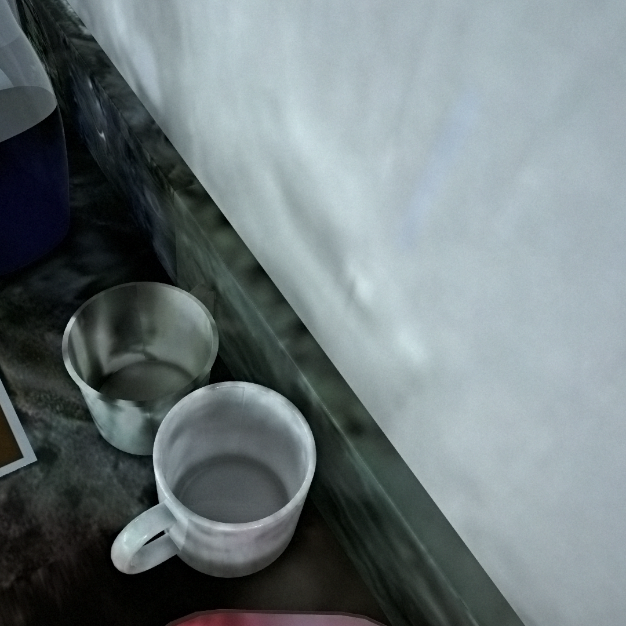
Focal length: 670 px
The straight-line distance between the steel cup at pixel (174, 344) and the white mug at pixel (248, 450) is 9 cm.
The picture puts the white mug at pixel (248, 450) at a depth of 41 cm.
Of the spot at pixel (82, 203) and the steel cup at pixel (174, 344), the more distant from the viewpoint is the spot at pixel (82, 203).
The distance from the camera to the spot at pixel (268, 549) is 35 cm.
